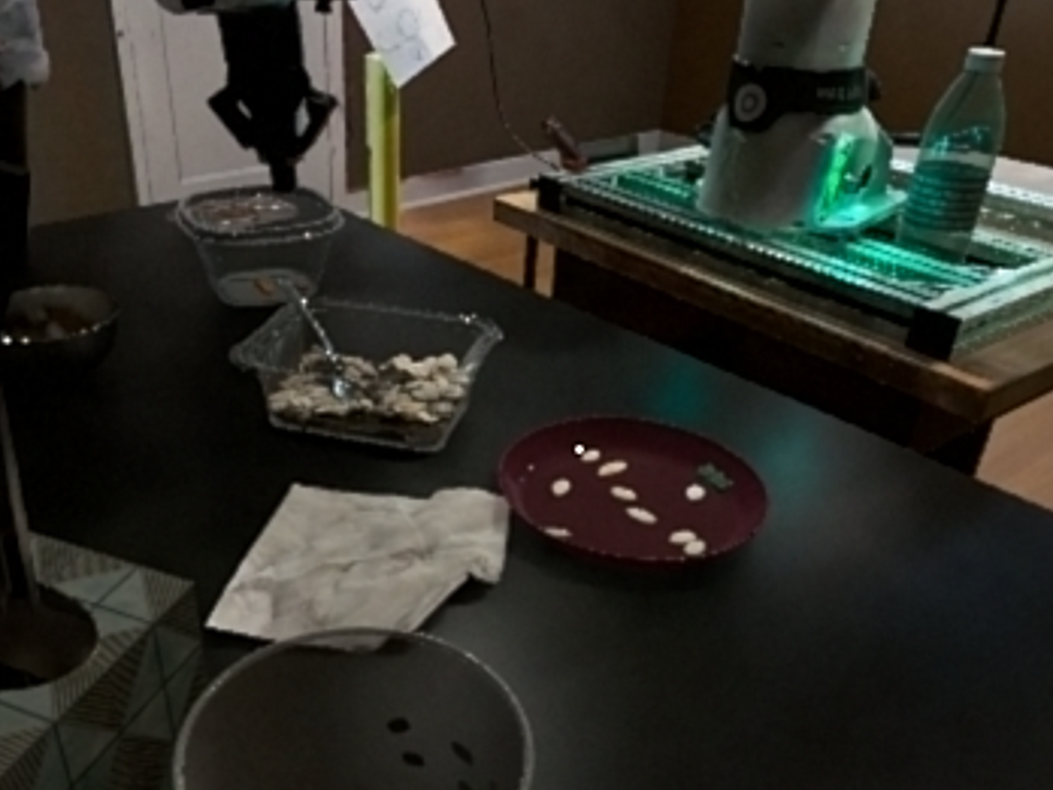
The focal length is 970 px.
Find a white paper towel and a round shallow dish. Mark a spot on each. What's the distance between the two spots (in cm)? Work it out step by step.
White paper towel: at (340, 564), depth ~ 61.1 cm
Round shallow dish: at (531, 476), depth ~ 71.7 cm
Difference across the image ~ 14.1 cm
Depth difference = 71.7 - 61.1 = 10.6 cm
Total distance = sqrt(difference across the image**2 + depth difference**2) = sqrt(14.1**2 + 10.6**2) = 17.6 cm
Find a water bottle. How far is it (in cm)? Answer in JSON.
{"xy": [963, 186], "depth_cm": 87.0}
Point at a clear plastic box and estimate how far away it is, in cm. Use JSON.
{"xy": [288, 331], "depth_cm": 79.9}
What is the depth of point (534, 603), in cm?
59.4
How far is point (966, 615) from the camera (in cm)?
59.1
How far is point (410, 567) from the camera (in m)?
0.610
